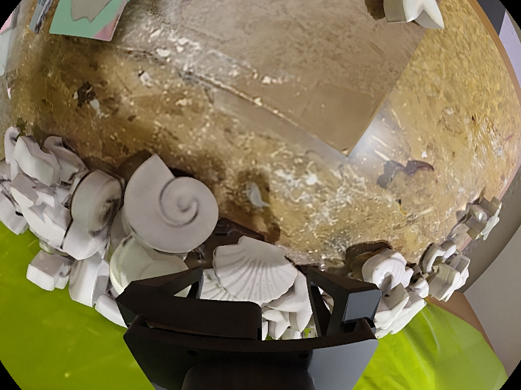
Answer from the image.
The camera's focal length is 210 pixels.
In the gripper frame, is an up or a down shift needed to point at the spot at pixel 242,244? up
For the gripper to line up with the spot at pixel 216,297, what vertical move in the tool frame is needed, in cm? down by 3.7
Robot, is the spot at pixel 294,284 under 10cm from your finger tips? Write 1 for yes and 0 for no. 1
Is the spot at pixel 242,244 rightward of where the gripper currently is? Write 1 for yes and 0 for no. 0
